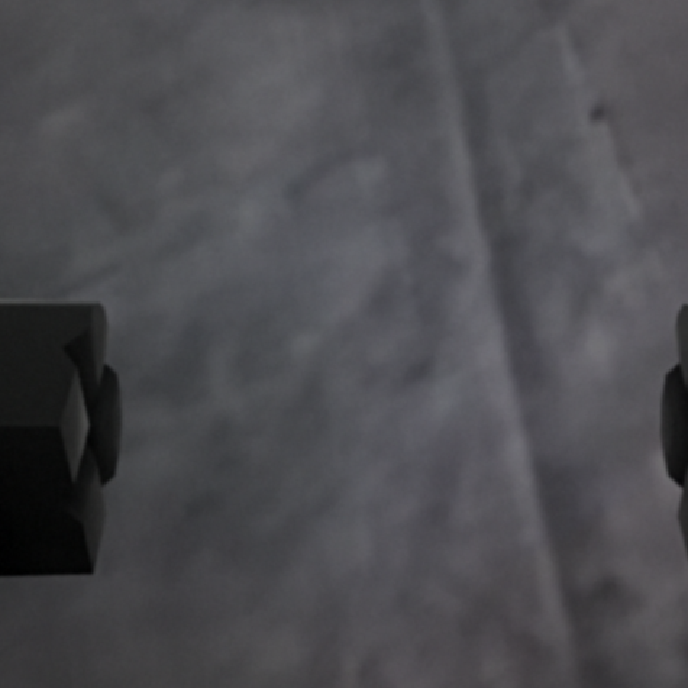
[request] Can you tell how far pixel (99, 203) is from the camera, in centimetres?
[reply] About 28.1 centimetres
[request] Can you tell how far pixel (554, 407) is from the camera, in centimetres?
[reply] About 27.5 centimetres
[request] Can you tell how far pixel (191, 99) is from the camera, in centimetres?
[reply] About 27.9 centimetres
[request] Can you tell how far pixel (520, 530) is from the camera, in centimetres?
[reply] About 27.6 centimetres
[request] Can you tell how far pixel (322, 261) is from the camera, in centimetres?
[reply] About 27.8 centimetres
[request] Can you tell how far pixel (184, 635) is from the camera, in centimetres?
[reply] About 28.2 centimetres
